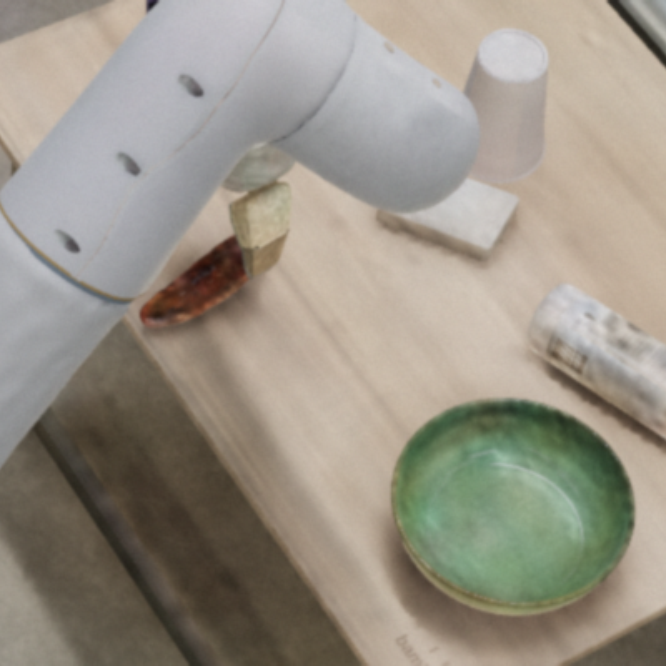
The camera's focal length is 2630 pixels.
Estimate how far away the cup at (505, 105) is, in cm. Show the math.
Actual size ≈ 14.5 cm
Opposite edges: (505, 28), (505, 182)
Size in the image = 182 - 28 = 154 px
Distance from the camera = focal length × actual size / size in the image = 2630 × 14.5 / 154 = 247.6 cm
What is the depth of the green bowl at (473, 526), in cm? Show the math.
Actual size ≈ 19.4 cm
Opposite edges: (427, 421), (594, 587)
Size in the image = √((594 - 427)² + (587 - 421)²) = 235 px
Distance from the camera = focal length × actual size / size in the image = 2630 × 19.4 / 235 = 217.1 cm
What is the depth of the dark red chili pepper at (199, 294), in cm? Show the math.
Actual size ≈ 3.9 cm
Opposite edges: (183, 272), (210, 307)
Size in the image = √((210 - 183)² + (307 - 272)²) = 44 px
Distance from the camera = focal length × actual size / size in the image = 2630 × 3.9 / 44 = 233.1 cm
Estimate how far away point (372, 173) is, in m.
1.704
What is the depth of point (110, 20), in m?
2.481
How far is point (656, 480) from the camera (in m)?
2.249
